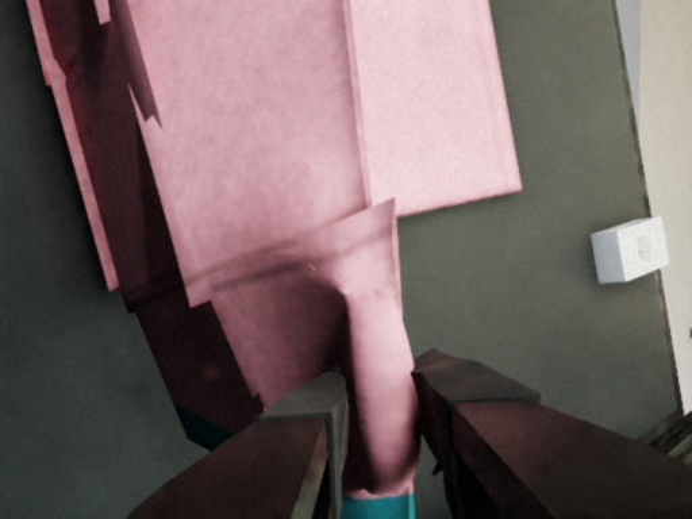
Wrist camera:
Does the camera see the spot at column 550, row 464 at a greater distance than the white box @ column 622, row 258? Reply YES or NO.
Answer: NO
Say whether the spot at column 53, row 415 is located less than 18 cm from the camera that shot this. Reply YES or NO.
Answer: NO
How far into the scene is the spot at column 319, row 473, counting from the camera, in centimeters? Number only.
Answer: 11
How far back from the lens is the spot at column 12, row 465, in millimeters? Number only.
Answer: 242
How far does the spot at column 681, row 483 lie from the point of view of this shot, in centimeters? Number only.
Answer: 8
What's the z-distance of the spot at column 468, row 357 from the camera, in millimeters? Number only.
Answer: 403
